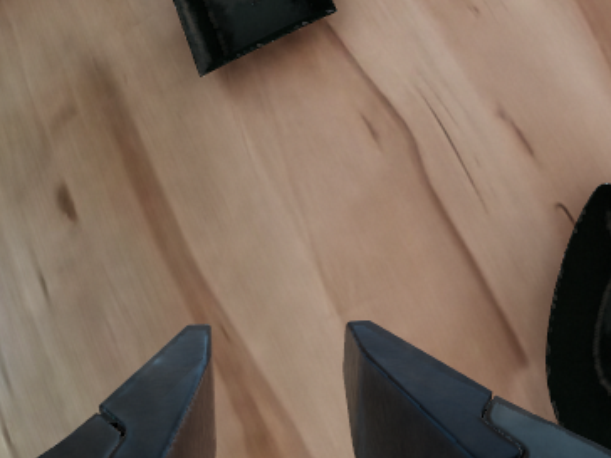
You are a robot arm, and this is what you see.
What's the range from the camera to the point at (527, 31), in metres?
The depth at the point at (527, 31) is 0.244 meters.
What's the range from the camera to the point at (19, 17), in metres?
The depth at the point at (19, 17) is 0.319 meters.
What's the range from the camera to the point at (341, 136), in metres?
The depth at the point at (341, 136) is 0.260 meters.
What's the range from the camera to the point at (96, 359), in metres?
The depth at the point at (96, 359) is 0.278 meters.
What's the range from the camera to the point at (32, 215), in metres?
The depth at the point at (32, 215) is 0.298 meters.
